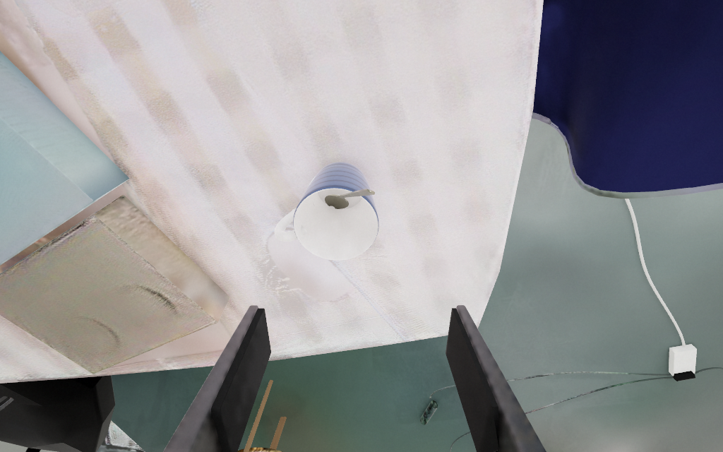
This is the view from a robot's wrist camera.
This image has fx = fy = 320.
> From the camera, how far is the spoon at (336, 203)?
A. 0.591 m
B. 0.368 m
B. 0.368 m
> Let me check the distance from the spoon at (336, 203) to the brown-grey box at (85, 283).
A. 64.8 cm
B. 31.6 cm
B. 31.6 cm
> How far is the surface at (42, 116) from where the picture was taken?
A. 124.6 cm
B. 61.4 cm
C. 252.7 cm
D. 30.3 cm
D. 30.3 cm
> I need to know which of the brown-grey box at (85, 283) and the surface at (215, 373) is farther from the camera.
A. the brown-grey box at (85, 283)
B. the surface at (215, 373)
A. the brown-grey box at (85, 283)
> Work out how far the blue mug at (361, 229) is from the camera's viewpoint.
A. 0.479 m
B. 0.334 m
B. 0.334 m
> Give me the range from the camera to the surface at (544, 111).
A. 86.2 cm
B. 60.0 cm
B. 60.0 cm
